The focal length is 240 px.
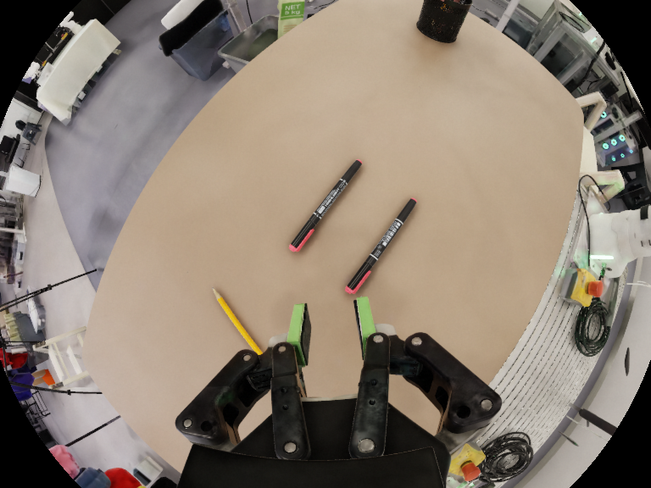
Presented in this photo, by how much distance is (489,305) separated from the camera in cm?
25.3

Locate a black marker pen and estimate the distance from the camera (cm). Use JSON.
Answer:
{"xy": [379, 250], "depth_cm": 25.8}

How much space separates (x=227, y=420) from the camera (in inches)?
3.49

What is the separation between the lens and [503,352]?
9.66 inches

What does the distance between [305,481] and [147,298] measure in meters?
0.37

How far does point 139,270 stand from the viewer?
287mm

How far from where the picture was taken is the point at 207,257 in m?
0.28

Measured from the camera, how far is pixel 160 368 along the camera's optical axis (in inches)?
10.74

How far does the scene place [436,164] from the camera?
0.892ft

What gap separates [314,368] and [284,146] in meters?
0.28

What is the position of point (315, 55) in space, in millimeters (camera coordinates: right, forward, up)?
(-16, 297, 302)

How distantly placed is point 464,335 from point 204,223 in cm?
36.8

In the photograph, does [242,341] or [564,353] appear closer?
[242,341]

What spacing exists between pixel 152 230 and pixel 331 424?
0.35 m

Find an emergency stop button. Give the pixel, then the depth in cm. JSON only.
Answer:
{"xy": [572, 289], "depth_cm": 32.4}

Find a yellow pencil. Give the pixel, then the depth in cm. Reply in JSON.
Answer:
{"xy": [219, 297], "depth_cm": 26.9}

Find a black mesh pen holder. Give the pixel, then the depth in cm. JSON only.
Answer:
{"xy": [430, 12], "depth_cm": 23.8}

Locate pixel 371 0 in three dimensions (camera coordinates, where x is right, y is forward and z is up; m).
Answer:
(0.098, 0.307, 0.517)

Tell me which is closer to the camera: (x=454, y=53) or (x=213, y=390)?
(x=213, y=390)

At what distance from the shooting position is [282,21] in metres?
0.99

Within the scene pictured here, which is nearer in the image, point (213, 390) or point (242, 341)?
point (213, 390)
